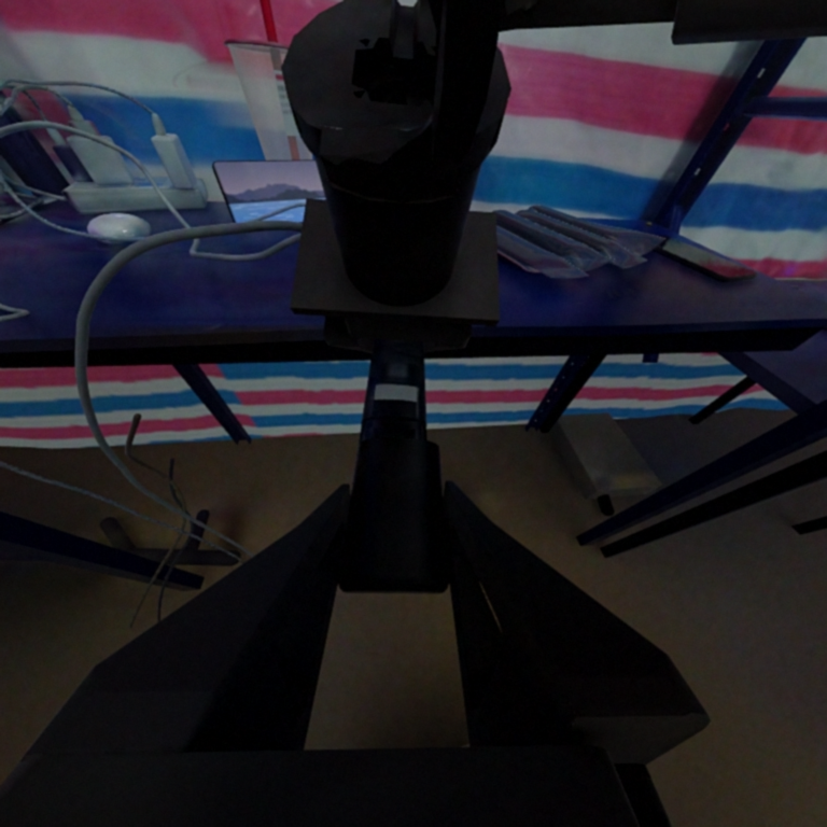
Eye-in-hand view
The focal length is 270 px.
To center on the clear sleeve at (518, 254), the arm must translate right.
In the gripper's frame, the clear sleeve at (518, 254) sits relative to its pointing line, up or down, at 10 centimetres up.
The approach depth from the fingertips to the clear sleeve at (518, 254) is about 32 centimetres.
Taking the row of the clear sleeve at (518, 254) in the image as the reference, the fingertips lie below it.
